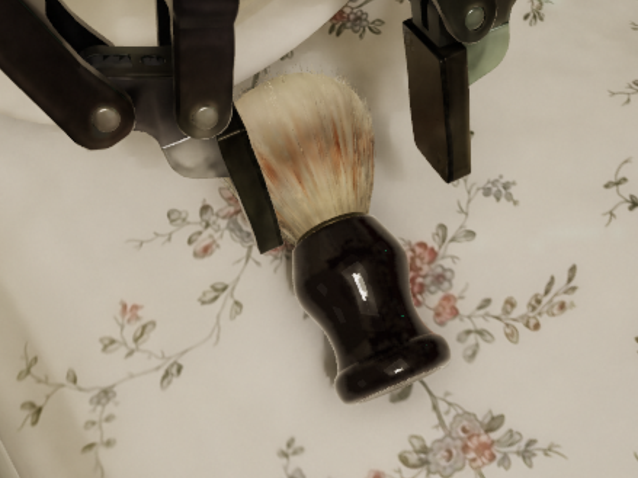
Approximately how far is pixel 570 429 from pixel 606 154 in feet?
0.317

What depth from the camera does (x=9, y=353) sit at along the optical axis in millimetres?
237

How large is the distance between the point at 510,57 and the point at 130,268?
0.161 meters

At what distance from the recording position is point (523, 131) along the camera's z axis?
24.0 centimetres

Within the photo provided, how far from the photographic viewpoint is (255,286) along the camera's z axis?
0.232 metres

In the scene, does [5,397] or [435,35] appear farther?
[5,397]

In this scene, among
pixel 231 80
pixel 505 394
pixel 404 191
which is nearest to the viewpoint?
pixel 231 80

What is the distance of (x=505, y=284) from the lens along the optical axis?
0.223m

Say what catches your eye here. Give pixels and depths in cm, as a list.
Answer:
- brush (332,140): 20.2 cm

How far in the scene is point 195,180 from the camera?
9.70 inches

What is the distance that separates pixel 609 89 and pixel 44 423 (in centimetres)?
23.3

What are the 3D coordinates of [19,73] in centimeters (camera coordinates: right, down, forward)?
(-5.3, -2.9, 11.8)

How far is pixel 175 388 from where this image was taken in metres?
0.221

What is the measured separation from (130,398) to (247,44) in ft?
0.405

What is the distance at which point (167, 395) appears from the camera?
0.723 feet

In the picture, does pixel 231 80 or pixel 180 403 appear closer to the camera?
pixel 231 80

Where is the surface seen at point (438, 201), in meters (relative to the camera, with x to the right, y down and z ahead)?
(0.042, -0.013, 0.235)

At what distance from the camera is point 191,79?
0.129 metres
